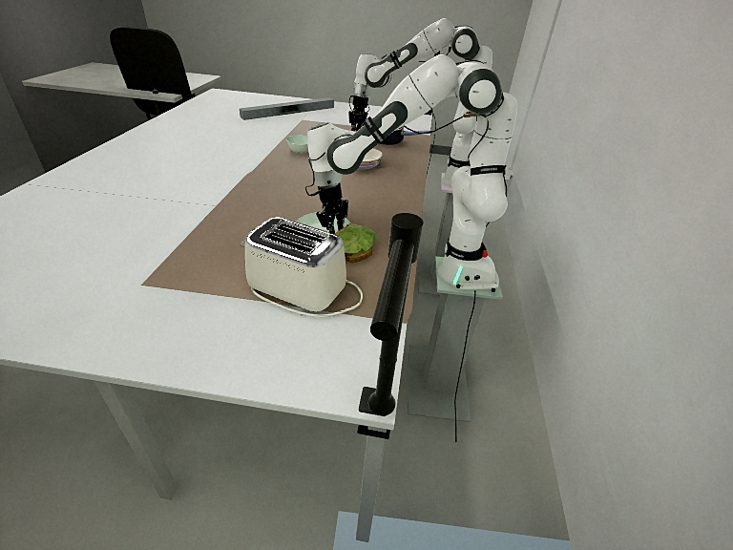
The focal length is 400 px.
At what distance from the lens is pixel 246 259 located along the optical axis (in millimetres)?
1103

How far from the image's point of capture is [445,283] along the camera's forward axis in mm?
1460

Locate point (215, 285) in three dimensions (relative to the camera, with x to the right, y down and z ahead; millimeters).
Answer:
(-444, 29, 1185)

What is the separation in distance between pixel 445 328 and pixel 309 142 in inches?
33.93

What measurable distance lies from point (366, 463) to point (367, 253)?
0.627 m

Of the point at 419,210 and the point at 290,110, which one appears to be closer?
the point at 419,210

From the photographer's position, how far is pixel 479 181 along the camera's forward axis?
1210 mm

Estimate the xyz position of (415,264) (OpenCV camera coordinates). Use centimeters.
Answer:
(16.2, -3.6, 132.8)

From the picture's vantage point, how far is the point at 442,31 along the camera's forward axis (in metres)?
1.716

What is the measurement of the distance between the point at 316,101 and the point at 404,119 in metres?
1.676

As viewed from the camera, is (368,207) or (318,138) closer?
(318,138)

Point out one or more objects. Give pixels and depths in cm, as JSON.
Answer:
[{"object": "green lettuce leaf", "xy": [362, 236], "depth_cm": 133.8}, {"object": "cream toaster", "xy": [292, 270], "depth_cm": 104.3}]

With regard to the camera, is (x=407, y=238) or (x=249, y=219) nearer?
(x=407, y=238)

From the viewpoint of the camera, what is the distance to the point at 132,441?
46.55 inches

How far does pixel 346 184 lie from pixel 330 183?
1.697 feet

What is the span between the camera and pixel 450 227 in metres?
2.237

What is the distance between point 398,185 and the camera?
1.786m

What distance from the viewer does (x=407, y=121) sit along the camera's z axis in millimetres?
1113
